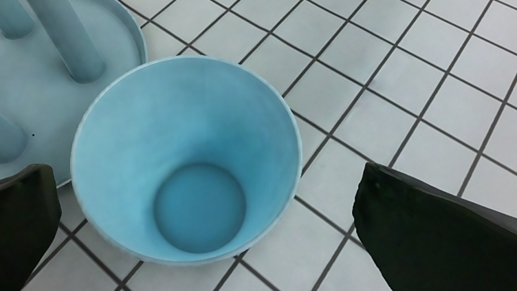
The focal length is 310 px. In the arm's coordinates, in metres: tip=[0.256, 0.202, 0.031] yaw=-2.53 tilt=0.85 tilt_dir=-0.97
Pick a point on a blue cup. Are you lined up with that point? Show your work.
Blue cup: pixel (218, 157)
Spot straight below the gripper: (214, 225)
Error right in the picture ≈ 0.001 m
Error up in the picture ≈ 0.037 m
Picture right, in the arm's axes = (cos(yaw), sin(yaw)) = (cos(-2.53), sin(-2.53)) = (-0.819, -0.574)
Picture up, in the arm's axes = (-sin(yaw), cos(yaw)) = (0.574, -0.819)
Move = error right · picture right + error up · picture up = 0.001 · (-0.819, -0.574) + 0.037 · (0.574, -0.819) = (0.020, -0.031) m
New position = tip + move = (0.256, 0.202) + (0.020, -0.031) = (0.276, 0.171) m
Length of the move = √(0.020² + (-0.031)²) = 0.037 m
Lined up (within 0.02 m)? 0.037 ≥ 0.02, so no
